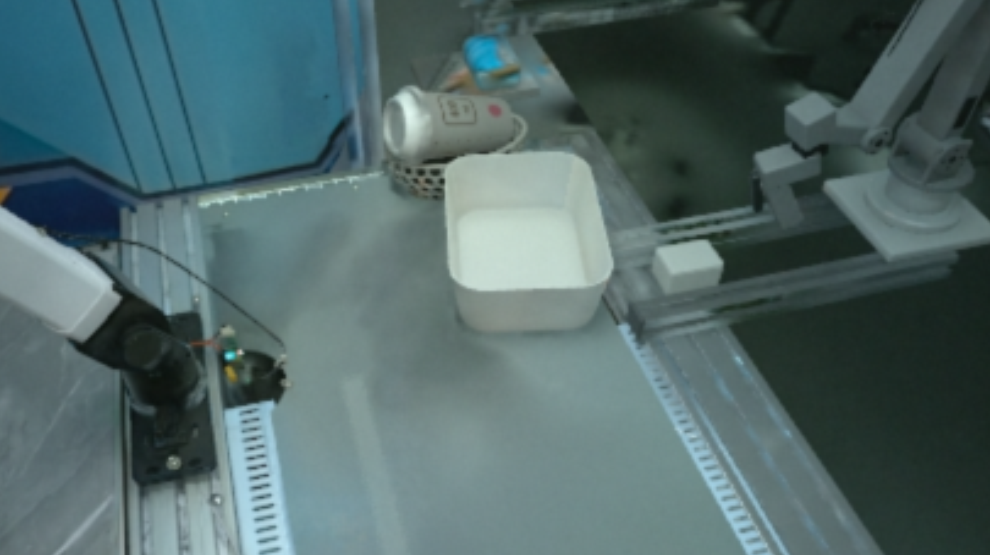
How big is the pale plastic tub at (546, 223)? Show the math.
Physical span ~ 16.2 cm
Opposite edges: (447, 245), (606, 238)
Apparent span = sqrt((606 - 447)**2 + (245 - 238)**2) = 159 px
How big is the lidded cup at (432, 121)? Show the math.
Physical span ~ 14.2 cm
Opposite edges: (384, 130), (508, 107)
Apparent span = sqrt((508 - 384)**2 + (130 - 107)**2) = 126 px
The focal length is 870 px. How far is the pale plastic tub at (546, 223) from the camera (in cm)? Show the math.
Depth = focal length * physical span / apparent span = 870 * 16.2 / 159 = 88.6 cm
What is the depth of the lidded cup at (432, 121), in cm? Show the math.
Depth = focal length * physical span / apparent span = 870 * 14.2 / 126 = 98.0 cm
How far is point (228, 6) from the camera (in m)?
0.883
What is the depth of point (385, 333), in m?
0.877
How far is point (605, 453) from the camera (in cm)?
77.6
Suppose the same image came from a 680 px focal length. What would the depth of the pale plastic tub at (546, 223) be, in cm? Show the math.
Depth = focal length * physical span / apparent span = 680 * 16.2 / 159 = 69.3 cm
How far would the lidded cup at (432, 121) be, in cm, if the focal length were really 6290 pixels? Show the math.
Depth = focal length * physical span / apparent span = 6290 * 14.2 / 126 = 708.9 cm
